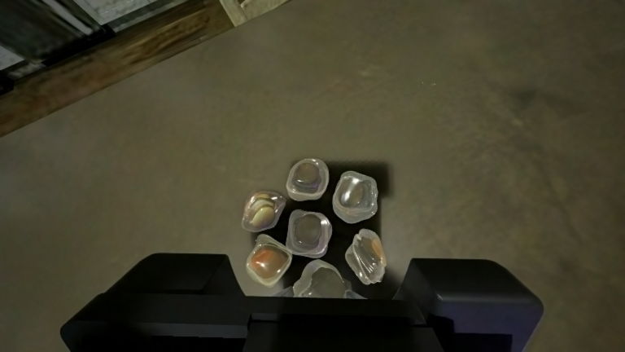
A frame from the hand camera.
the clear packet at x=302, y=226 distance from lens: 180 mm
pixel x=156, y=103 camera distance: 280 mm
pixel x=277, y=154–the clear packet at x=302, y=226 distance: 96 mm
